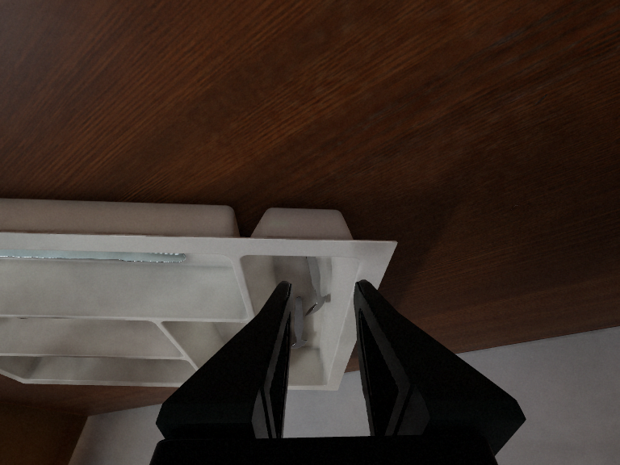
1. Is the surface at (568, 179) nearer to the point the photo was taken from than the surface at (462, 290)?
yes
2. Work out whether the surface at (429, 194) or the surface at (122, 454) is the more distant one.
surface at (122, 454)
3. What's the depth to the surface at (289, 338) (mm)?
129
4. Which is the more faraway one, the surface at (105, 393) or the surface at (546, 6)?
surface at (105, 393)
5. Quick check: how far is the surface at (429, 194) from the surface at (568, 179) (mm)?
87
